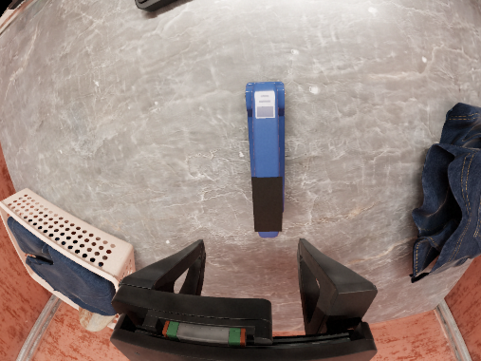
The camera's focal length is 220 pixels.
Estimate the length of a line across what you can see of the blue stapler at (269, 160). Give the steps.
Physical size: about 3.6 cm
Opposite edges: (250, 160), (284, 160)
Apparent size = 284 - 250 = 34 px
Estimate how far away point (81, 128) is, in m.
0.22
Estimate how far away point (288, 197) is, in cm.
25.9
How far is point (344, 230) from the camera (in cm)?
28.3
